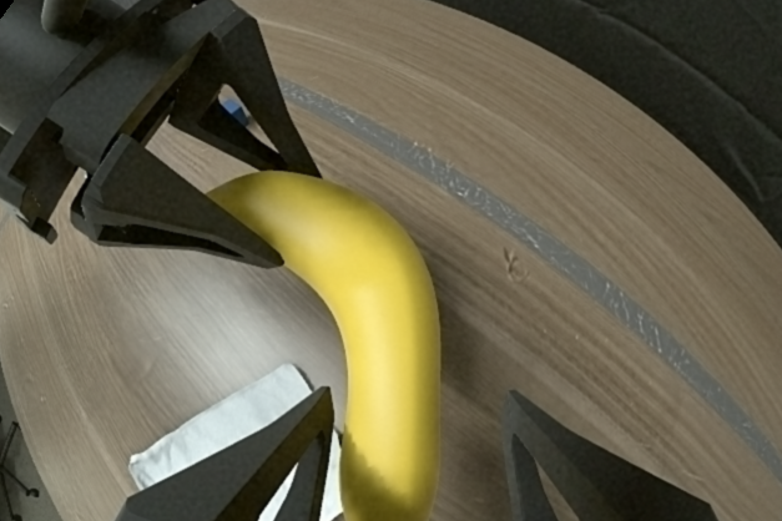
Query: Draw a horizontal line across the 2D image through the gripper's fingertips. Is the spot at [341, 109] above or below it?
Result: above
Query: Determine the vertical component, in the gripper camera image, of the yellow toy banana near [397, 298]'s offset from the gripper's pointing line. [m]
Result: up by 0.035 m
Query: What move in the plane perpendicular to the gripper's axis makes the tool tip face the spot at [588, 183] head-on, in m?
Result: right by 0.147 m, up by 0.053 m
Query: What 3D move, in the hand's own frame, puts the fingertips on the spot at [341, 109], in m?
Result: left by 0.071 m, up by 0.113 m, forward by 0.253 m
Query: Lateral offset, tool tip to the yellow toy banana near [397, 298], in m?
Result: left by 0.006 m
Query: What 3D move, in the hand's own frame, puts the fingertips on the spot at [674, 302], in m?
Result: right by 0.212 m, down by 0.025 m, forward by 0.130 m
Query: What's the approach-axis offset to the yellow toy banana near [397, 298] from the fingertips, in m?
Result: 0.007 m
